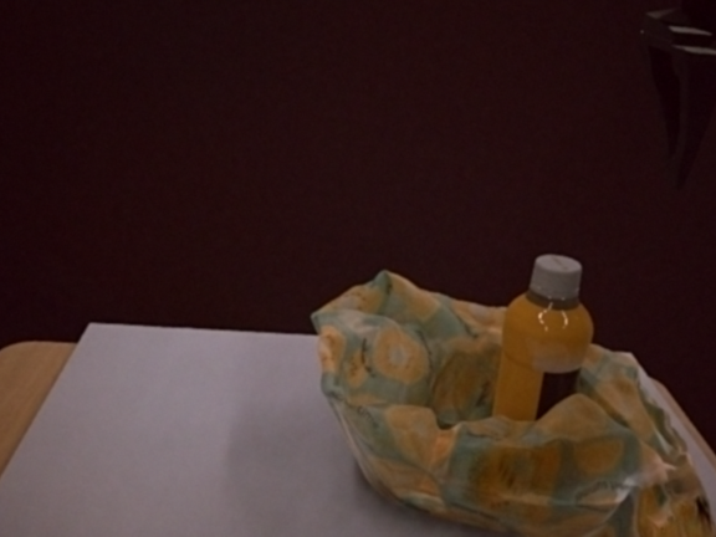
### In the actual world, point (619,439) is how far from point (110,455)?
33.8 cm

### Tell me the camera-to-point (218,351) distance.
74.6 cm

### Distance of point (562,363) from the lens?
55.2 cm

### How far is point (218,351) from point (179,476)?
18.4 cm

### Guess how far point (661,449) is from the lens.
59.4 cm

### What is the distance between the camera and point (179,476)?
57.5 cm

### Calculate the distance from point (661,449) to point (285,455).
26.5 cm

